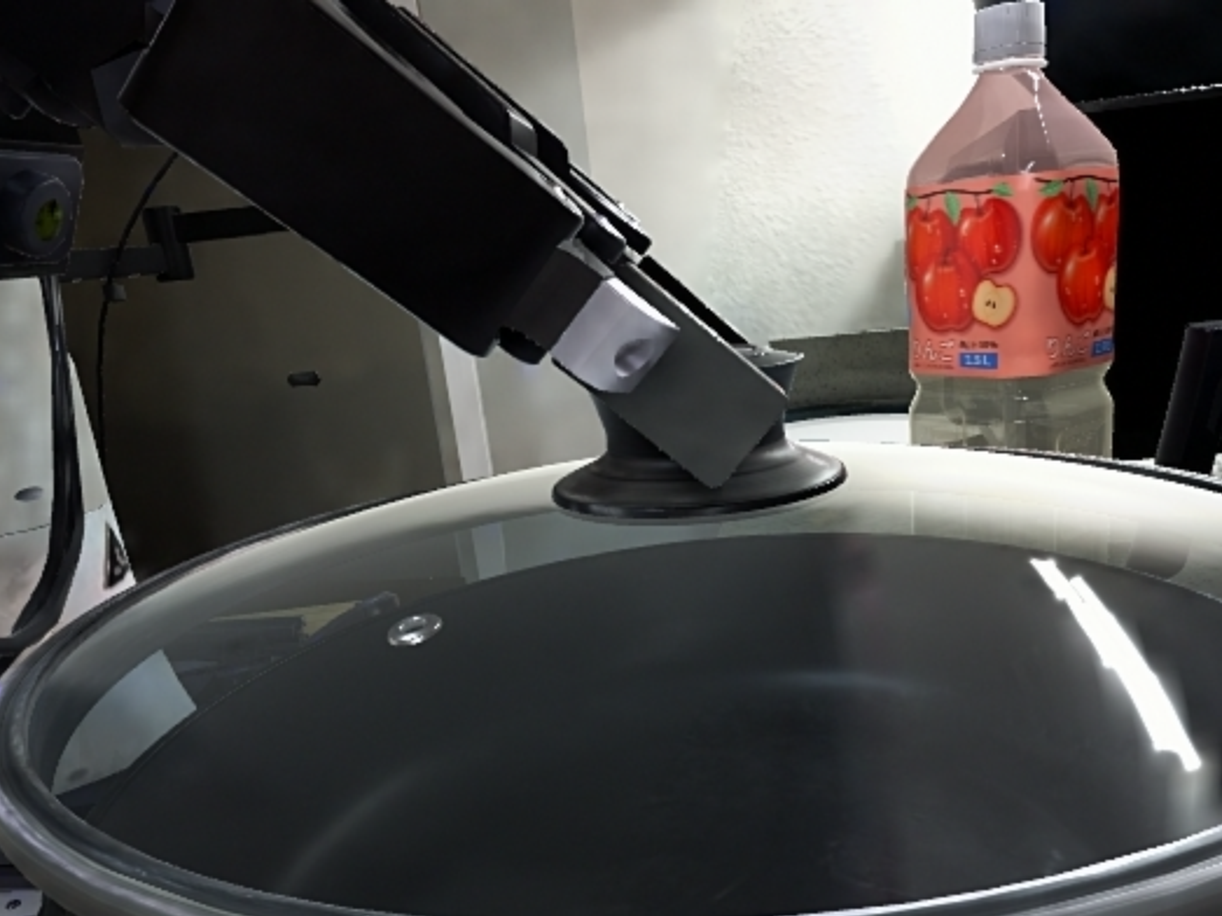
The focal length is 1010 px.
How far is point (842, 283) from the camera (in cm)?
119.6
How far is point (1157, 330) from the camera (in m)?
0.69
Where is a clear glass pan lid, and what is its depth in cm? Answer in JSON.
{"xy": [982, 830], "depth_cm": 10.7}
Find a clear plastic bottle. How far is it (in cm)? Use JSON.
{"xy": [1043, 288], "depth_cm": 44.6}
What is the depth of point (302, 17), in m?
0.13
